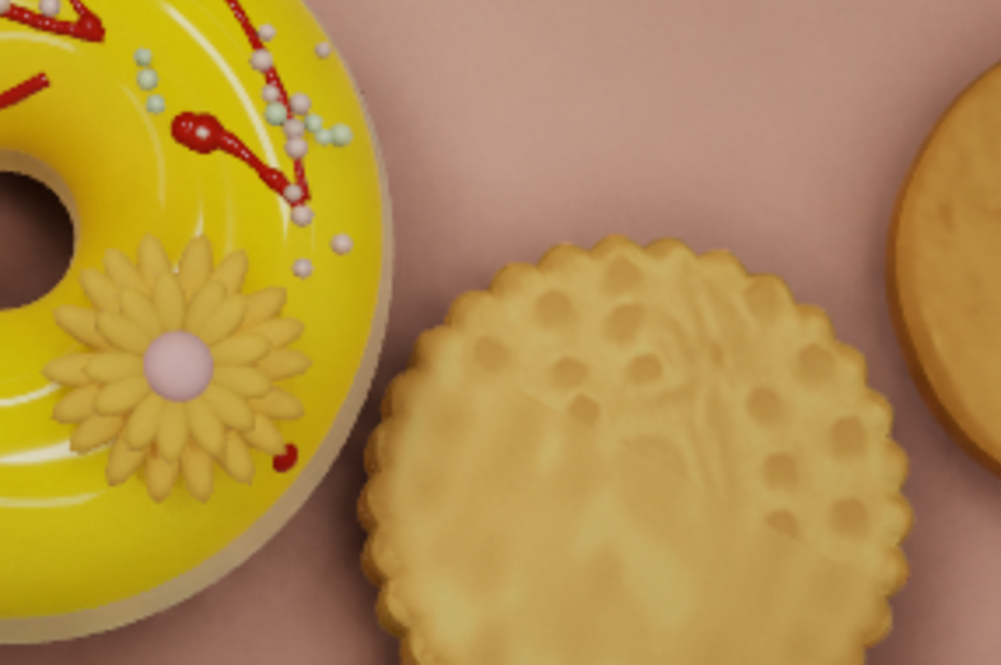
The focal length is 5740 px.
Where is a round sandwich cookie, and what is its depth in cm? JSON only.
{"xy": [691, 491], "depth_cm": 49.4}
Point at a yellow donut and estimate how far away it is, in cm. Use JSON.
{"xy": [274, 229], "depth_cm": 47.8}
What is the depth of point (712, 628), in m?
0.492
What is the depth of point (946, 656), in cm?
50.6
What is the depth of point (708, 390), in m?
0.495
